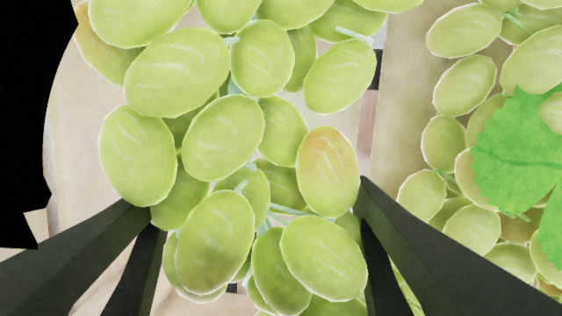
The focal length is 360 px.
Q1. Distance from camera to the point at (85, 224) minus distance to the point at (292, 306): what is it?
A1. About -21 millimeters

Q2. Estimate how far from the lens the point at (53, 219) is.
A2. About 157 millimeters

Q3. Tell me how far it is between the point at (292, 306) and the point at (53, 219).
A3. About 115 millimeters

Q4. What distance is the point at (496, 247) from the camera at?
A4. About 153 millimeters

